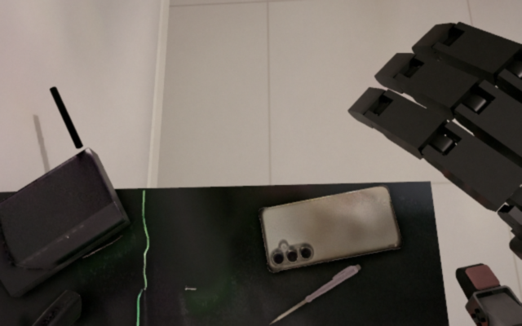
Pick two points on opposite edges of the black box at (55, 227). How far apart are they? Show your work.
Real size ~ 12.0 cm
Endpoints: (28, 184), (75, 259)
Size in pixels = sqrt((75 - 28)**2 + (259 - 184)**2) = 89 px
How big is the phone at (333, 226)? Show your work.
Real size ~ 17.1 cm
Endpoints: (264, 240), (395, 215)
Size in pixels = sqrt((395 - 264)**2 + (240 - 215)**2) = 133 px
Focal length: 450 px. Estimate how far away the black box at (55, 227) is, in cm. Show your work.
Depth = focal length * real size / size in pixels = 450 * 12.0 / 89 = 60.7 cm
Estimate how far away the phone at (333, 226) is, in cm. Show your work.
Depth = focal length * real size / size in pixels = 450 * 17.1 / 133 = 57.9 cm
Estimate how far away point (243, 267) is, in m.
0.59
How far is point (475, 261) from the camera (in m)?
1.35
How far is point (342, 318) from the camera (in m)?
0.56
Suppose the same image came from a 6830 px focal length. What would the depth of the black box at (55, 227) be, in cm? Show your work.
Depth = focal length * real size / size in pixels = 6830 * 12.0 / 89 = 920.9 cm
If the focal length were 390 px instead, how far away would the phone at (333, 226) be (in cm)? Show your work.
Depth = focal length * real size / size in pixels = 390 * 17.1 / 133 = 50.1 cm
